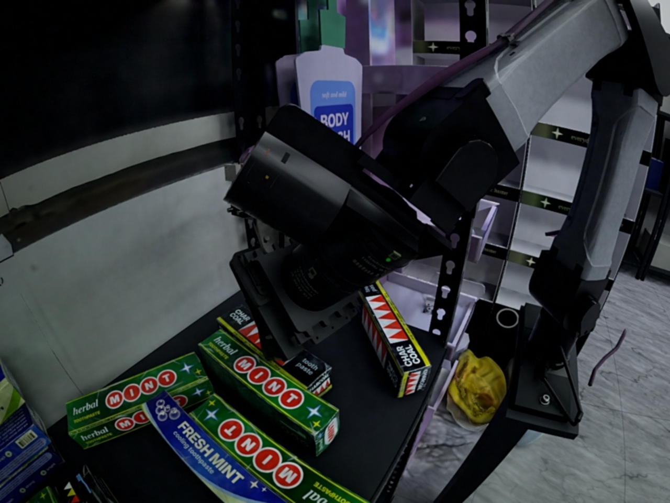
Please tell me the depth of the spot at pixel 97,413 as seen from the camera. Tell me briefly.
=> The depth is 247 millimeters.
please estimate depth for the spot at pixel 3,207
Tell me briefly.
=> Somewhere near 192 millimeters.
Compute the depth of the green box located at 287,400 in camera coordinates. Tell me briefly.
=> The green box located at 287,400 sits about 282 millimeters away.
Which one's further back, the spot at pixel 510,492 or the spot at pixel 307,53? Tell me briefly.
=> I'd go with the spot at pixel 510,492.
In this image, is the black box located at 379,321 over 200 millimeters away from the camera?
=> yes
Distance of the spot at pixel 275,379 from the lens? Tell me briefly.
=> Approximately 304 millimeters.
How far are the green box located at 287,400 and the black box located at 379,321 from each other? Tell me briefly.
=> Best guess: 155 millimeters.
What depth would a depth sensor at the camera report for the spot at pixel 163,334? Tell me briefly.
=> Approximately 416 millimeters.
